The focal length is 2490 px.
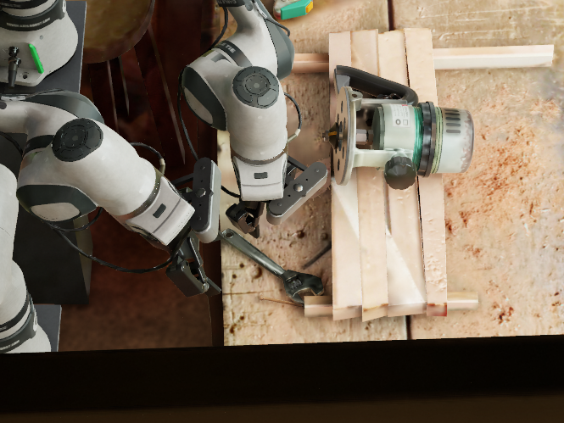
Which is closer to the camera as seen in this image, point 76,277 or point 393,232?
point 393,232

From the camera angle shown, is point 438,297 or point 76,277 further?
point 76,277

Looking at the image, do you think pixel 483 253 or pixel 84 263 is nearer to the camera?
pixel 483 253

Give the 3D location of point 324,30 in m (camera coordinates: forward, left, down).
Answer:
(4.247, -0.072, -0.308)

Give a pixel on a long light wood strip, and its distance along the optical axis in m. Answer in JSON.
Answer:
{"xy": [538, 57], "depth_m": 4.167}

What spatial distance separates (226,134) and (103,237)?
0.814 meters

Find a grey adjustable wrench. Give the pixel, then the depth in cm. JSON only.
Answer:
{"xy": [295, 280], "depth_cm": 397.0}

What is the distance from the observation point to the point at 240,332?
3927mm

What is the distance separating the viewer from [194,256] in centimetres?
344.8

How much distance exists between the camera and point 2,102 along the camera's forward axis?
338.8 cm

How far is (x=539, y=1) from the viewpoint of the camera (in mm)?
4267

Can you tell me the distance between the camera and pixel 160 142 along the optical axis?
4899 mm

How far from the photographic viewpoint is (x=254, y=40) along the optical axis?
3.738 metres

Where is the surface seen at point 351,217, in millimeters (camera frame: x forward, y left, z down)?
(3965, -111, 9)

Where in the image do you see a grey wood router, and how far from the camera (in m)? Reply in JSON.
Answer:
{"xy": [379, 123], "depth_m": 3.922}

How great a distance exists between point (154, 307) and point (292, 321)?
35.29 inches

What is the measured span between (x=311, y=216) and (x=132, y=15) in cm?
65.0

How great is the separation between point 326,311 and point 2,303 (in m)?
0.556

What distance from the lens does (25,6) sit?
13.276ft

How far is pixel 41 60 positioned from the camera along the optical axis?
4146 millimetres

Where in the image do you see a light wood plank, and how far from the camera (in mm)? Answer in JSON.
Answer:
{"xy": [376, 217], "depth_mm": 3963}
